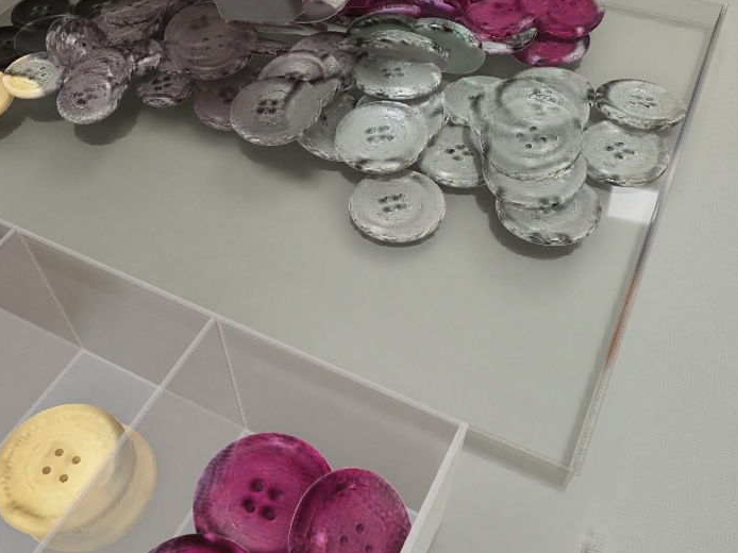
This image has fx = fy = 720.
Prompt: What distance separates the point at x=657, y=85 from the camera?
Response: 0.235 m.

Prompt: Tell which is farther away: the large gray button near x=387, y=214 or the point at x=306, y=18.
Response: The large gray button near x=387, y=214.

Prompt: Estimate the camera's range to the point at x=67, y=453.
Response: 0.149 m.

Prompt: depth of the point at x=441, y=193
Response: 0.204 m.

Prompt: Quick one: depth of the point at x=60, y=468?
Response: 0.146 m.

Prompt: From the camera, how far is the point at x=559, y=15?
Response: 0.245 m.

